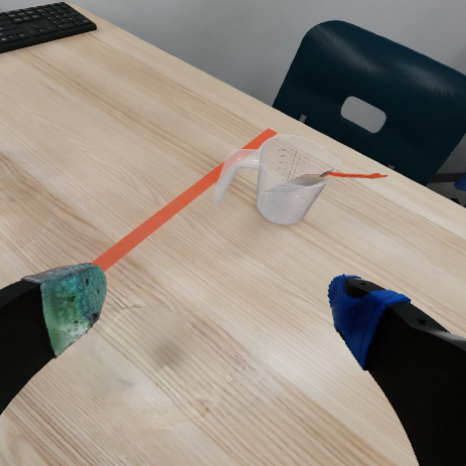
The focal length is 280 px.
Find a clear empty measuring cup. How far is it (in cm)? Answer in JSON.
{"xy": [284, 203], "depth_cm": 34.1}
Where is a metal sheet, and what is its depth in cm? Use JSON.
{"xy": [312, 179], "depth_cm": 30.1}
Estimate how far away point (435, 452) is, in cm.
7.2
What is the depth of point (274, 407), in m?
0.26
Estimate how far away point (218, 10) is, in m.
0.80
